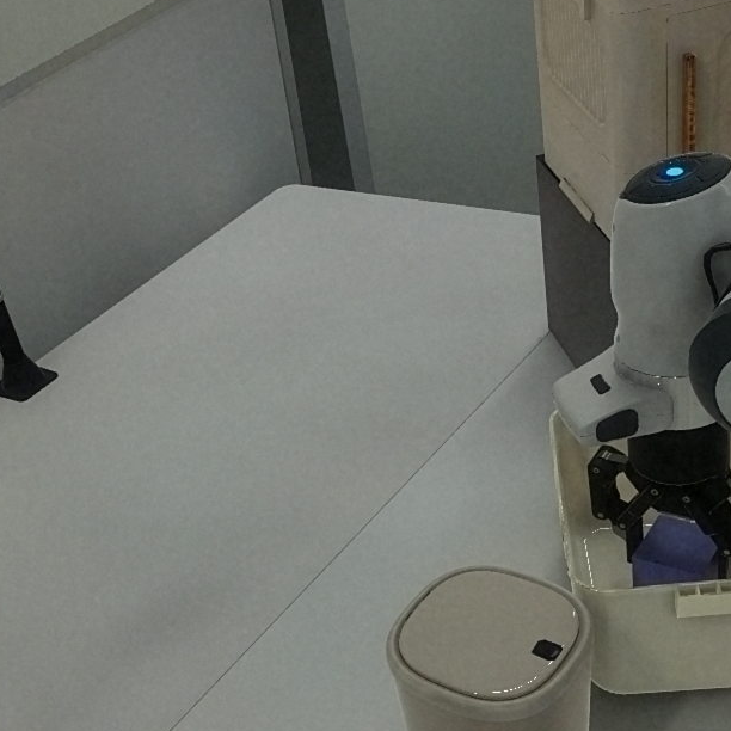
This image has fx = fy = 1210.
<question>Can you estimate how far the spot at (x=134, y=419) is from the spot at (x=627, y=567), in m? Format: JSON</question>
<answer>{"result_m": 0.62}</answer>
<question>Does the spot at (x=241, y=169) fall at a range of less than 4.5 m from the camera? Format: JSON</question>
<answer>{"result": true}</answer>
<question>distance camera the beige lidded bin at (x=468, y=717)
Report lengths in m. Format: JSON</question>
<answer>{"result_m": 0.78}</answer>
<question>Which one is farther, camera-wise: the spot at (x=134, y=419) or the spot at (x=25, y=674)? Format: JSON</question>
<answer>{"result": "spot at (x=134, y=419)"}</answer>
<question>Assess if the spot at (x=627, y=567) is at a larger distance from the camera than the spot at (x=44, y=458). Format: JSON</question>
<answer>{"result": false}</answer>
